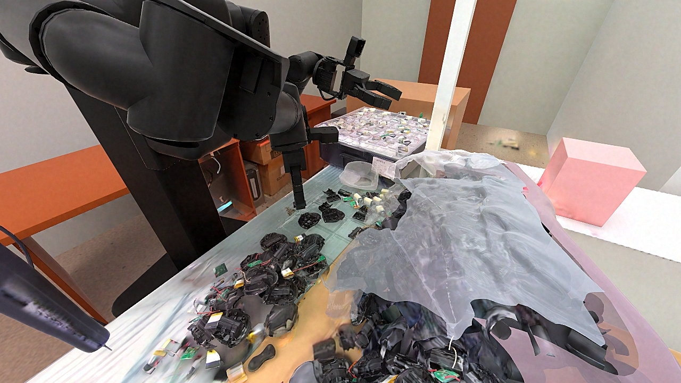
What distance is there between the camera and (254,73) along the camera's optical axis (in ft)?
0.970

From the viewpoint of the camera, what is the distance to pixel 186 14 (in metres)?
0.206

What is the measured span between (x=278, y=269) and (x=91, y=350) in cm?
27.7

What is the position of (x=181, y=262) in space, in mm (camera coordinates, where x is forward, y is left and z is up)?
(979, 633, -283)

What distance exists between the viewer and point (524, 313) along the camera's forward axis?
1.070 ft

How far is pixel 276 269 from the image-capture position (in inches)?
18.78

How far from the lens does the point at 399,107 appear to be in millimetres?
1682

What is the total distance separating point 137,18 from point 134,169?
467mm

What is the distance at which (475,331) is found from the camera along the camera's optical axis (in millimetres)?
331

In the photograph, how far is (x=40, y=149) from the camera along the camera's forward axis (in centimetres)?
132.7

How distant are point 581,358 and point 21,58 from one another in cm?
82.8

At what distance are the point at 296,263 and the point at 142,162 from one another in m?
0.554

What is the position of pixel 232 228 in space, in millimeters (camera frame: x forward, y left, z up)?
(1249, 550, -188)

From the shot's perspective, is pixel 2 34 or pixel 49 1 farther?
pixel 2 34

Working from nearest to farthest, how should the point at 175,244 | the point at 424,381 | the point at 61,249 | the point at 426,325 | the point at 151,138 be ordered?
the point at 151,138 < the point at 424,381 < the point at 426,325 < the point at 175,244 < the point at 61,249

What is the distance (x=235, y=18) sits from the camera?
0.624m

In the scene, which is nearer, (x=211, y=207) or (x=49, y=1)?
(x=49, y=1)

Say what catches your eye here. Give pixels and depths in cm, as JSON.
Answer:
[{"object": "pink box", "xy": [600, 173], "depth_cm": 59.1}, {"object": "translucent container", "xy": [351, 177], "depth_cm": 79.4}, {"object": "clear-lidded tray", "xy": [385, 128], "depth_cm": 91.2}, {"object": "dark electric screwdriver", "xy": [58, 313], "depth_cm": 31.1}]
